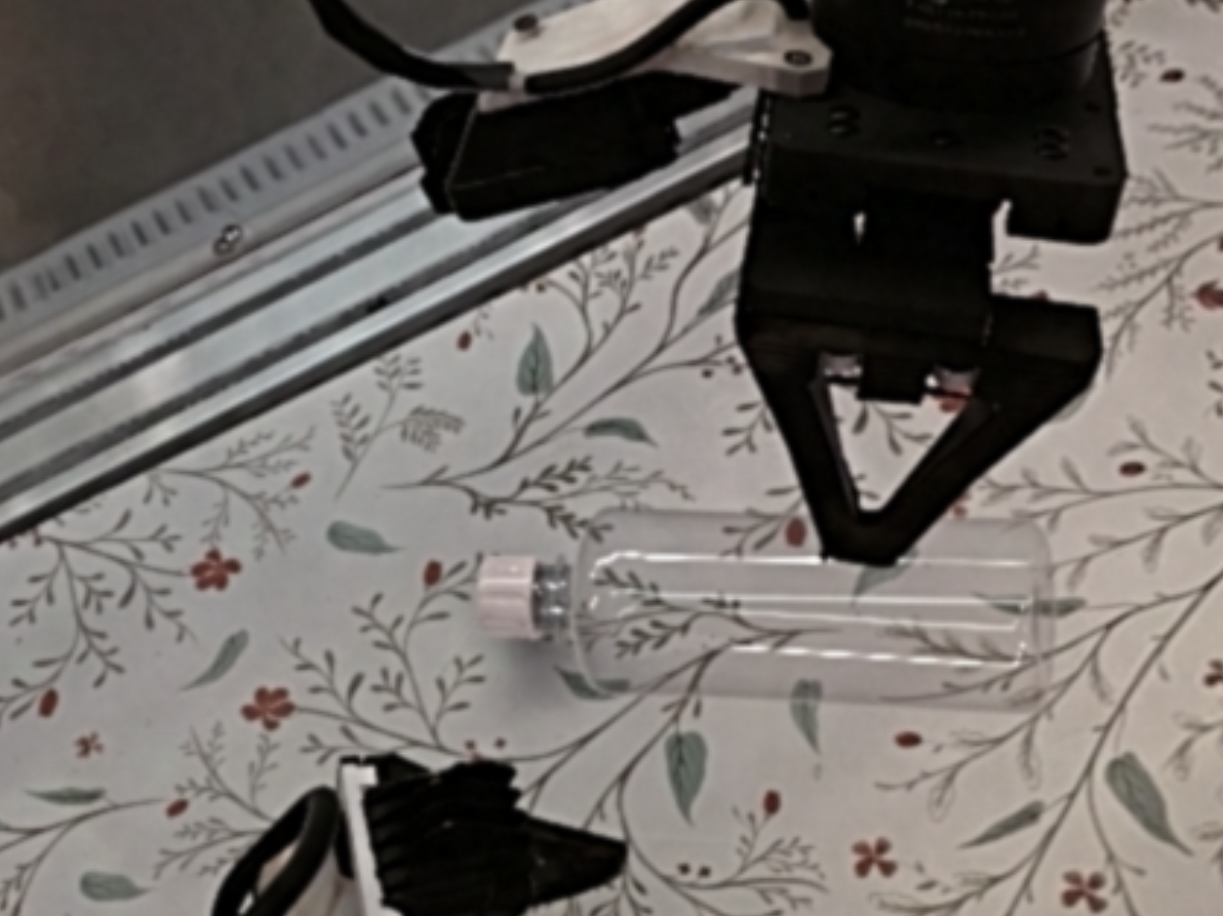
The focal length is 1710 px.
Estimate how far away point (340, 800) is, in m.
0.38
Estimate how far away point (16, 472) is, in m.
0.71
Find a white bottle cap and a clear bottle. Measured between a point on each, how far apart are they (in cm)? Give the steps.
White bottle cap: pixel (510, 589), depth ~ 58.1 cm
Clear bottle: pixel (984, 657), depth ~ 52.4 cm
Offset across the image ~ 14.1 cm
Depth offset = 58.1 - 52.4 = 5.7 cm
Distance = sqrt(offset across the image**2 + depth offset**2) = sqrt(14.1**2 + 5.7**2) = 15.2 cm
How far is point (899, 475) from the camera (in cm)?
61.9
